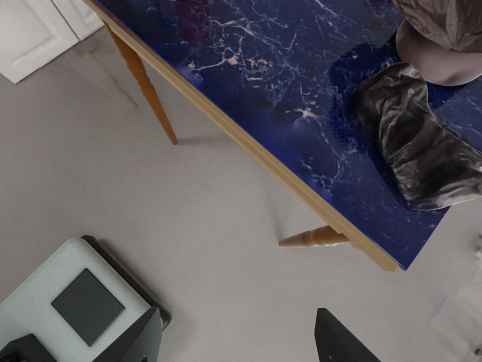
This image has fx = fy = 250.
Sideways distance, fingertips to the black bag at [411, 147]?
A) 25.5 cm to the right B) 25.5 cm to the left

A)

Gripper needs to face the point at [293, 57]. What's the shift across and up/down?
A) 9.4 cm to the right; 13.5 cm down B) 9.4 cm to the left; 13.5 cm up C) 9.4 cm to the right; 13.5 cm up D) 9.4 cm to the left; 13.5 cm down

C)

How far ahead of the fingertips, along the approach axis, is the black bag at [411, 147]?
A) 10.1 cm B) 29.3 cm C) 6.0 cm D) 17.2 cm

B)

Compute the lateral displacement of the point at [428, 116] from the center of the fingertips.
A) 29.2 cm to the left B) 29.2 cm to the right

B)

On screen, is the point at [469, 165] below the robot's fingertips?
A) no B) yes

A)

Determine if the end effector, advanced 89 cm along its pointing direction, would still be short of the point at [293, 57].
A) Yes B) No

B)

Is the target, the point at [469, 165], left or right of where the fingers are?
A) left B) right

B)

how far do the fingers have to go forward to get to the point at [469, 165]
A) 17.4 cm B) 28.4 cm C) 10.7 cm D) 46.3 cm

B)

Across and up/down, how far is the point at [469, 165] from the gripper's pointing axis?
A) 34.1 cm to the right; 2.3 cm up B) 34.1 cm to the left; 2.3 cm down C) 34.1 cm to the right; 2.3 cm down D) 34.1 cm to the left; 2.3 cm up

C)

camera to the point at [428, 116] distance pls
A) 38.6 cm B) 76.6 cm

A)

